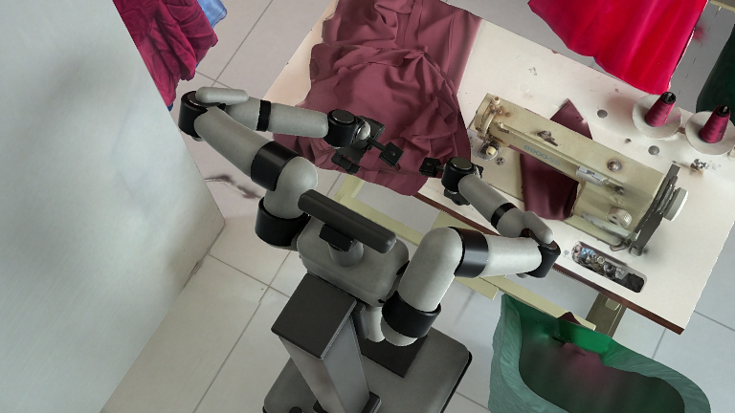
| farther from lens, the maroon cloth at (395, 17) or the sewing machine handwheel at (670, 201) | the maroon cloth |
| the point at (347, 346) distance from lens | 1.72 m |
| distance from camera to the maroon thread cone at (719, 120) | 2.02 m |
